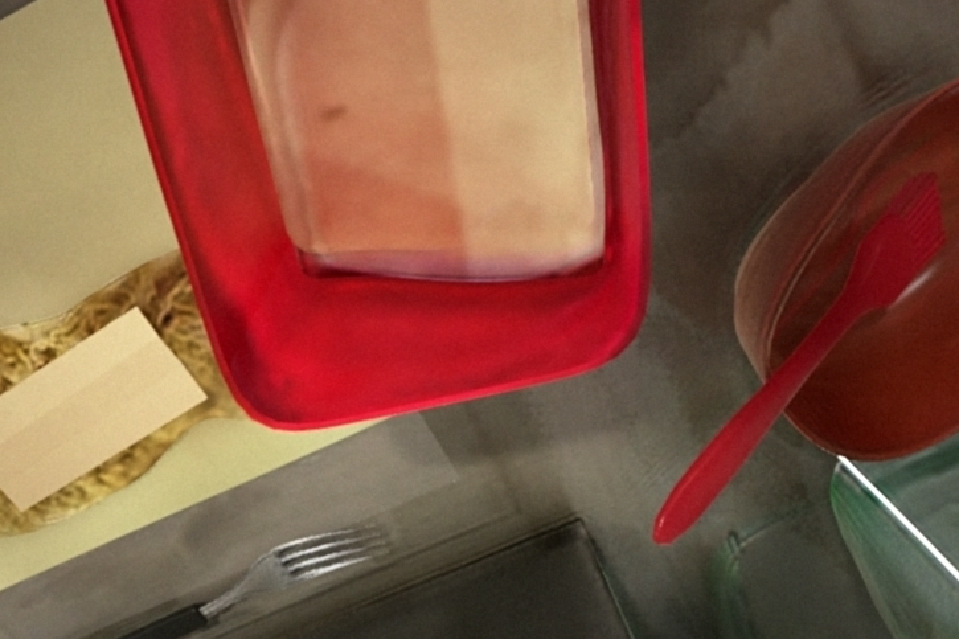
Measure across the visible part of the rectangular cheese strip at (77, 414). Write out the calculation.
Real size: about 4.8 cm
Endpoints: (45, 365), (106, 459)
Size in the image = sqrt((106 - 45)^2 + (459 - 365)^2) = 112 px
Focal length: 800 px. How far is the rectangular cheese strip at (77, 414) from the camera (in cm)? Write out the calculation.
Depth = focal length * real size / size in the image = 800 * 4.8 / 112 = 34.3 cm
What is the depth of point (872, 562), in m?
0.33
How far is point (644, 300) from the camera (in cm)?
20.9
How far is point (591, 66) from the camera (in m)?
0.20
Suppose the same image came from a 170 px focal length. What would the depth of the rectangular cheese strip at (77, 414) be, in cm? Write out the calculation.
Depth = focal length * real size / size in the image = 170 * 4.8 / 112 = 7.3 cm
